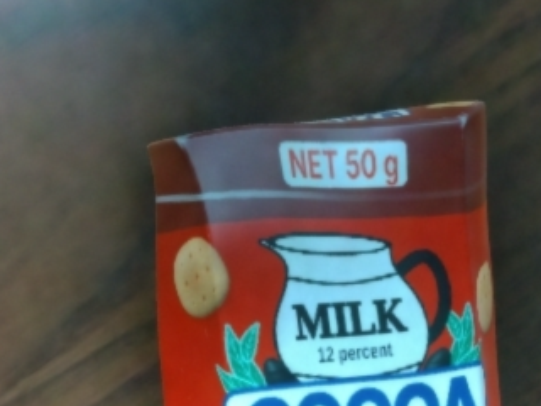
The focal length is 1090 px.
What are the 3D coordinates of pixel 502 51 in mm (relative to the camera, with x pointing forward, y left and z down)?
(271, -58, -38)

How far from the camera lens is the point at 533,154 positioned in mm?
274

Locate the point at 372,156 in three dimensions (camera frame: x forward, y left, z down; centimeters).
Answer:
(21.8, -2.0, -0.9)

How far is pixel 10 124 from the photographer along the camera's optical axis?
0.242m

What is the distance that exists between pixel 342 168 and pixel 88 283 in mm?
68

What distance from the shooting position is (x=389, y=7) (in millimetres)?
264

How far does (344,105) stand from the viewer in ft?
0.857

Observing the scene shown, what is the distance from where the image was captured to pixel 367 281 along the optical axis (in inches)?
8.51

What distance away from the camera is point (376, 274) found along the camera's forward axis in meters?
0.217

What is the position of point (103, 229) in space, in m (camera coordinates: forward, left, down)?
(0.248, 0.038, 0.006)

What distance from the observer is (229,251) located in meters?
0.210

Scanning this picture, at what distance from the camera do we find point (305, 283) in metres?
0.213

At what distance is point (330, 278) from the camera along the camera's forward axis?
214 millimetres
